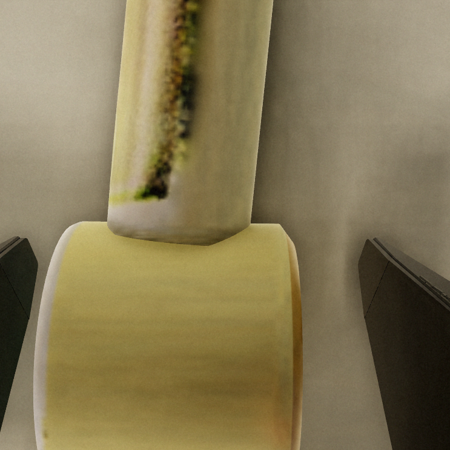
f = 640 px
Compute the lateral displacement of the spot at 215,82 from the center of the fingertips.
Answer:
0.5 cm right to line up with the spot at 215,82.
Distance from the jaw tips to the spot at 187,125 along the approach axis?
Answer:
0.5 cm forward.
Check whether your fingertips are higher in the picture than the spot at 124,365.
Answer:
Yes.
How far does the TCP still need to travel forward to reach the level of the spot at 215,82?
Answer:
Close to 1.2 cm.
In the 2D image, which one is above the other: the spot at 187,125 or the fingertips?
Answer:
The spot at 187,125 appears above the fingertips in the 2D image.
